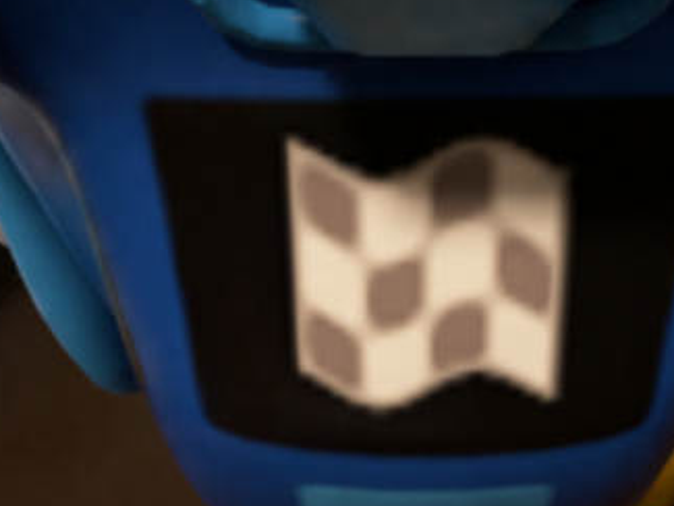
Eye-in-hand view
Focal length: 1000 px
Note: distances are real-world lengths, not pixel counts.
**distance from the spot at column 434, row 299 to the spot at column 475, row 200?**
about 7 mm

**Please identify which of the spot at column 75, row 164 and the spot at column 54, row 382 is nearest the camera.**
the spot at column 75, row 164

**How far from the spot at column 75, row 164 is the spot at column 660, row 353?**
about 39 mm

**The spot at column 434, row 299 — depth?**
about 62 mm

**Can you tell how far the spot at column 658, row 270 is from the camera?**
about 61 mm

